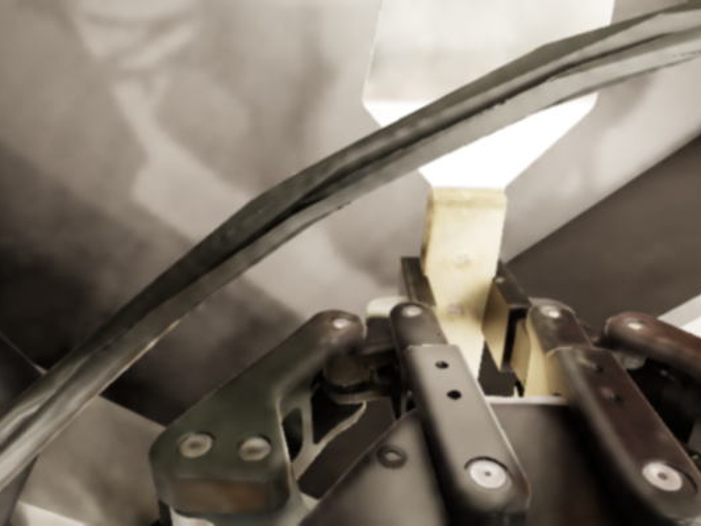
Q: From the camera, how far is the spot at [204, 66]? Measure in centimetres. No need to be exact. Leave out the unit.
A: 20
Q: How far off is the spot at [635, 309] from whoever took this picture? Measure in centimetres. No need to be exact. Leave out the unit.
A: 20
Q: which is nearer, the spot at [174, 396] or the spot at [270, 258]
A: spot at [270, 258]
